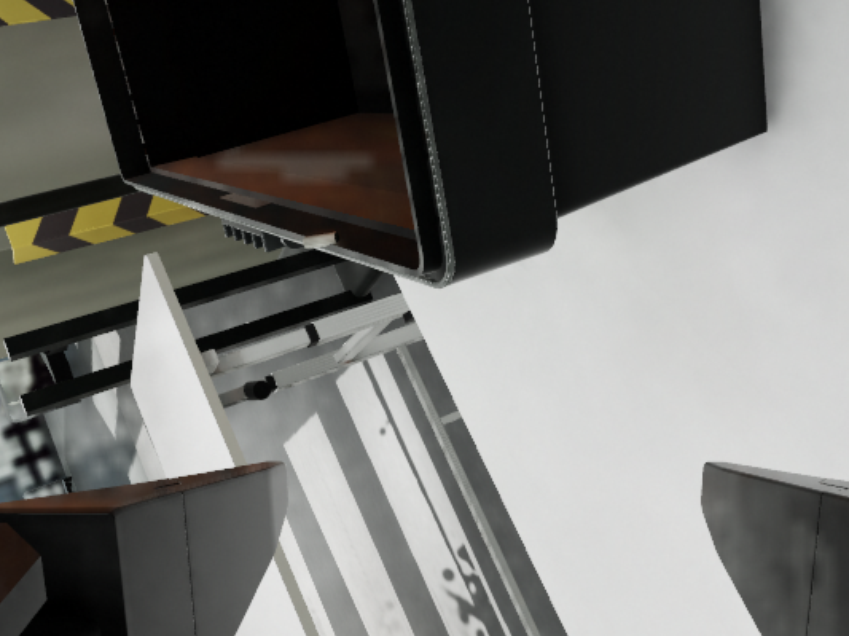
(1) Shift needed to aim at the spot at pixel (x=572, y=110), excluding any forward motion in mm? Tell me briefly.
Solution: Adjust 25 mm to the right and 69 mm up.
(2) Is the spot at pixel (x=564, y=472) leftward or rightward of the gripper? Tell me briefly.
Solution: From what I can see, right.
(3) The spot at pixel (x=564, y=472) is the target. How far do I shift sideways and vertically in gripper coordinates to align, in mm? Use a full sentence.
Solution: The gripper should go 47 mm to the right and 144 mm down.
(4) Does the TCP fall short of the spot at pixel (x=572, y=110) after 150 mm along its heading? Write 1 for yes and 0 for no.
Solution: 0
